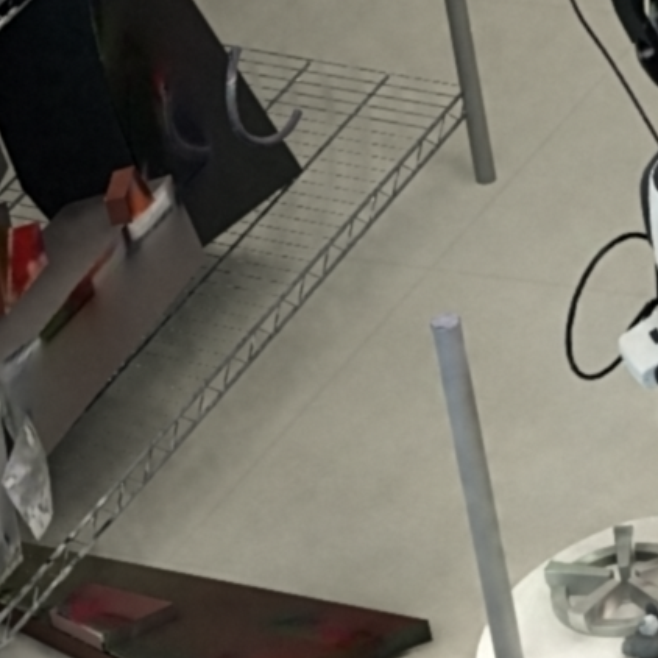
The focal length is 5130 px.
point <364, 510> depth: 5.45 metres
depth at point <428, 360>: 5.69 metres
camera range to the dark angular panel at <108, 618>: 5.26 metres
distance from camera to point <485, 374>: 5.64 metres
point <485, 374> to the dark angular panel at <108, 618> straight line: 0.61 metres
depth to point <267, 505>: 5.49 metres
